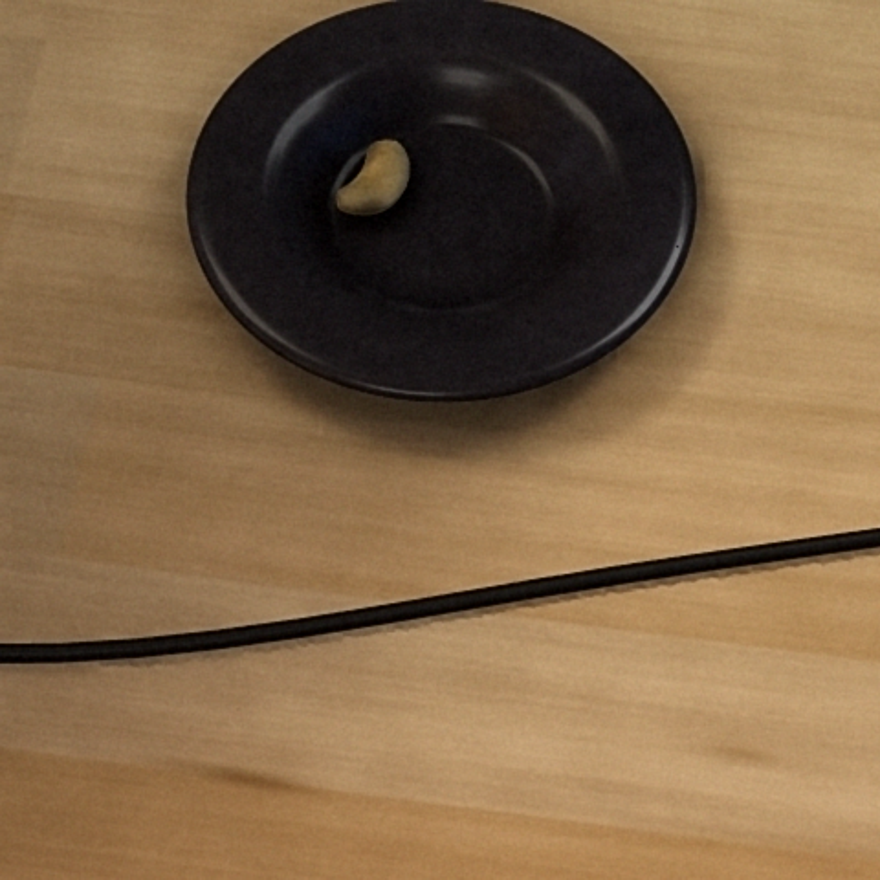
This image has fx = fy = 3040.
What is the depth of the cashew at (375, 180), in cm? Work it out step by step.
True size: about 1.0 cm
Edges: (361, 170), (399, 197)
Size in the image = sqrt((399 - 361)^2 + (197 - 170)^2) = 47 px
Depth = focal length * true size / size in the image = 3040 * 1.0 / 47 = 64.7 cm
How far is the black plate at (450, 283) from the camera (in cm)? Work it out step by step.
True size: about 11.1 cm
Edges: (185, 201), (696, 201)
Size in the image = 696 - 185 = 511 px
Depth = focal length * true size / size in the image = 3040 * 11.1 / 511 = 66.0 cm
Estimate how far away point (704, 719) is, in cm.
62.2
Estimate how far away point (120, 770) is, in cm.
60.9
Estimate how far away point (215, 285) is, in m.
0.65
